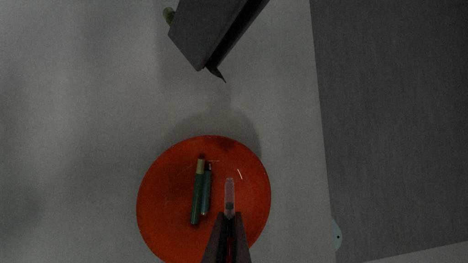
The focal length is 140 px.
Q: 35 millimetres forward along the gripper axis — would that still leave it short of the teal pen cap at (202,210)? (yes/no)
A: Yes
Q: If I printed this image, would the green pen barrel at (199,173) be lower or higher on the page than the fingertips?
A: The green pen barrel at (199,173) is higher in the image.
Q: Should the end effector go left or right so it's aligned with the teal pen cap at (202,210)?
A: Easy: left.
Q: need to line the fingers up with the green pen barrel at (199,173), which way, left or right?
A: Left, judging by the image.
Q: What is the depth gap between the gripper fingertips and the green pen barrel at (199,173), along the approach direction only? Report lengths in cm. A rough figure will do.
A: Approximately 6 centimetres.
